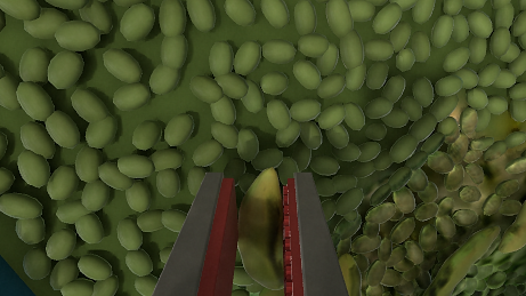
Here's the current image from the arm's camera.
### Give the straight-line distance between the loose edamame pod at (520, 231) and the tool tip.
~0.133 metres

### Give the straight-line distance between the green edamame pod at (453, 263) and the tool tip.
~0.102 metres

